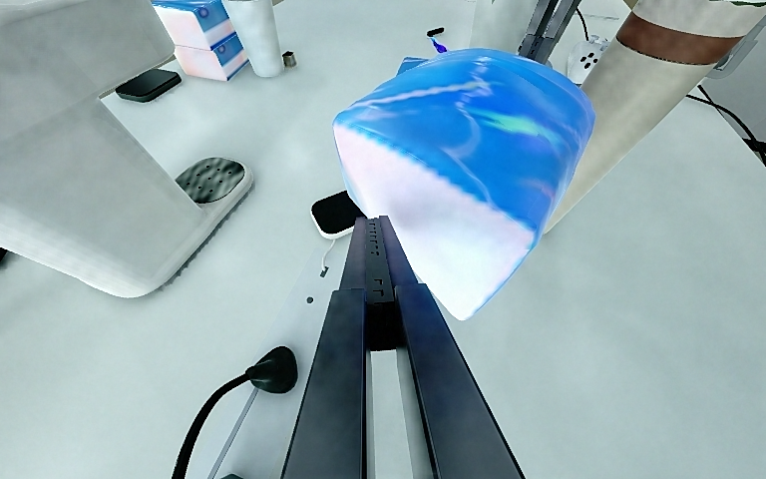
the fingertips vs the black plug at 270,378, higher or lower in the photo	Higher.
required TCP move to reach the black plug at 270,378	8 cm to the left / 14 cm down / 5 cm forward.
